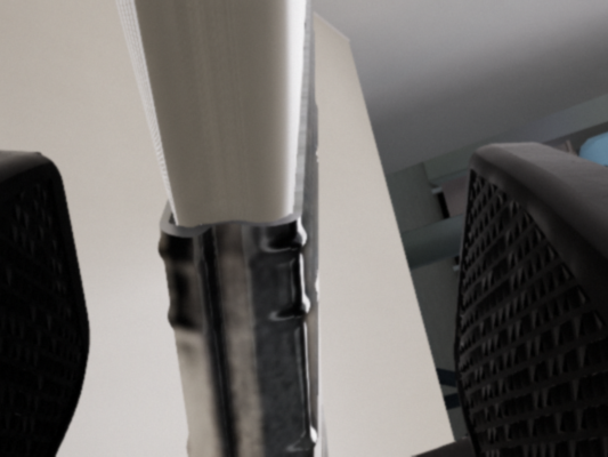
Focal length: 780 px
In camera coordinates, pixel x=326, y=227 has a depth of 590mm.
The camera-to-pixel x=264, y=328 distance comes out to 63mm.
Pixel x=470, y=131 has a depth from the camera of 1331mm.
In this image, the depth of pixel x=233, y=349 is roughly 64mm.
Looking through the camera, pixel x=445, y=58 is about 936mm away.
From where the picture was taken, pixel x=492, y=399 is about 61mm away.
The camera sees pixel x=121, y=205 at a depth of 358mm.
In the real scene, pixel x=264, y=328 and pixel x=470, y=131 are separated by 1312mm, point to point.
